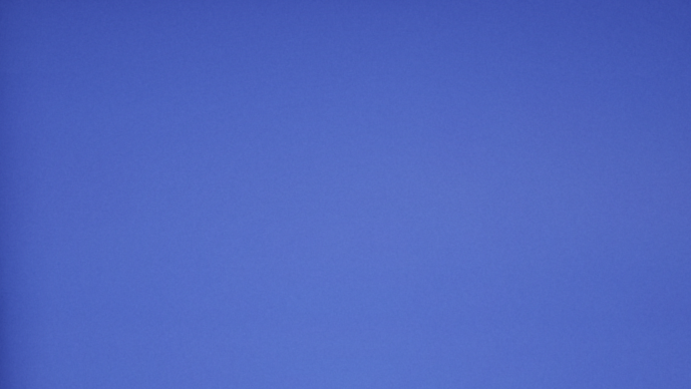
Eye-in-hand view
Operator: Depth to pixel (500, 223), please. Roughly is fine. Tell me briefly.
Robot: Maybe 3 centimetres.
Operator: distance camera pixel (411, 28)
Roughly is fine. Answer in a sentence.
Robot: That's 3 centimetres.
Operator: How far into the scene is pixel (296, 281), counting from the camera? Roughly is fine. Tell me briefly.
Robot: 3 centimetres or so.
Operator: Could you check if pixel (632, 259) is closer to the camera than 2 centimetres? Write 1 for yes and 0 for no.
Robot: 0
Operator: What's the z-distance of pixel (143, 183) from the camera? Roughly is fine. Tell me briefly.
Robot: Roughly 3 centimetres.
Operator: How far away from the viewer does pixel (595, 35) sit? Roughly is fine. Tell me briefly.
Robot: Close to 3 centimetres.
Operator: For this image, determine the depth of pixel (160, 57). Roughly is fine. Tell me briefly.
Robot: 3 centimetres, roughly.
